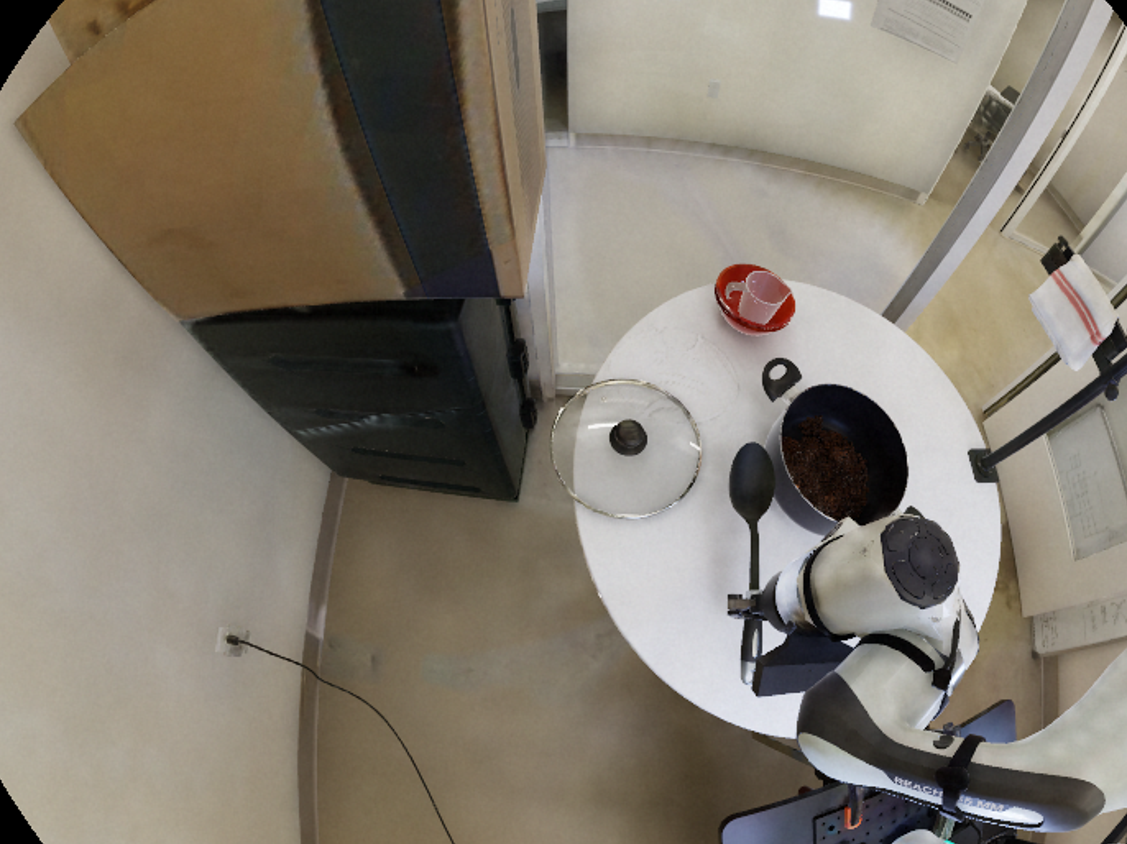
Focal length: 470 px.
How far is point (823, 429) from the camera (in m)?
0.777
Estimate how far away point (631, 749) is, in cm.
114.2
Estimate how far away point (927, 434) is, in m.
0.781
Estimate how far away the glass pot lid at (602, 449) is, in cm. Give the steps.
Physical size ≈ 24.7 cm
Endpoints: (548, 449), (701, 449)
Apparent size = 701 - 548 = 153 px
Depth = focal length × physical size / apparent size = 470 × 24.7 / 153 = 75.9 cm
